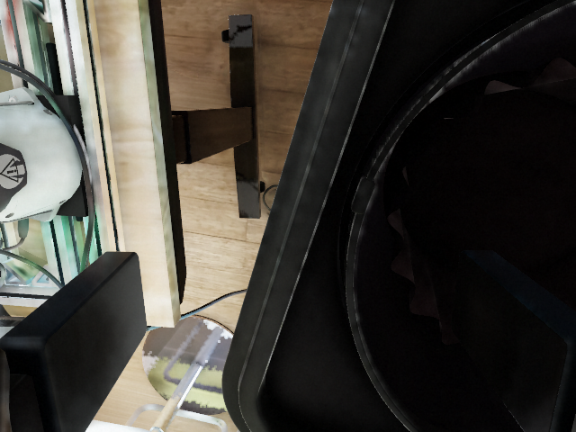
which nearer the point at 146,18 or the point at 454,264 = The point at 454,264
nearer item, the point at 196,183 vs the point at 242,127 = The point at 242,127
the point at 454,264 / the point at 337,147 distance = 0.14 m
sensor-to-point at 337,147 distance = 0.09 m
the point at 202,25 camera distance = 1.29 m
